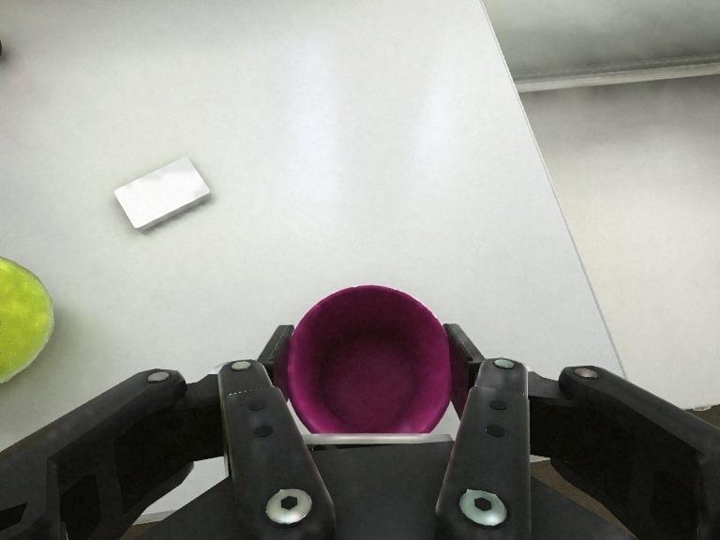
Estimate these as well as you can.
Prompt: Roughly how far is the white rectangular tile near (170, 187) from the pink cup near (390, 386) in the actual scene? I need it in centimeters. No need to be exact.
Response: roughly 18 cm

Prompt: Quick one: the white rectangular tile near (170, 187) nearer the lens than the pink cup near (390, 386)? True or false?
Response: false

Prompt: If you measured straight from the surface at (544, 39) to the surface at (489, 223) with a ruler, what would you get? I need it in centimeters. No need to be exact.
Response: roughly 41 cm

Prompt: How far away from the viewer does the surface at (489, 223) sit? I need it in centimeters. No need to be exact.
Response: roughly 25 cm

Prompt: Now determine: the surface at (297, 399) or the surface at (283, 232), which is farther from the camera?
Response: the surface at (283, 232)

